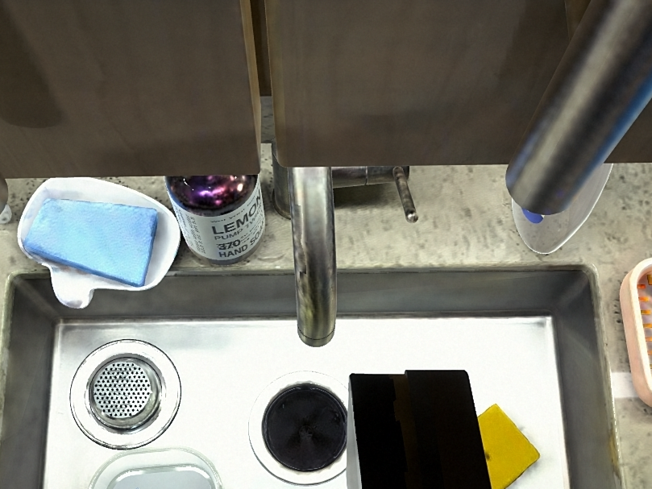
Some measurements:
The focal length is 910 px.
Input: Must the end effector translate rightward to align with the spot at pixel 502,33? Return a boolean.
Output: true
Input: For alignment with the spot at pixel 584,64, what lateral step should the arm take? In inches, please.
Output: right: 0.8
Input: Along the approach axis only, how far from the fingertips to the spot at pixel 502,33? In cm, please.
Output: 6.5
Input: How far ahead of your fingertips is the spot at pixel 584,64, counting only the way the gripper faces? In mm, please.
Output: 22
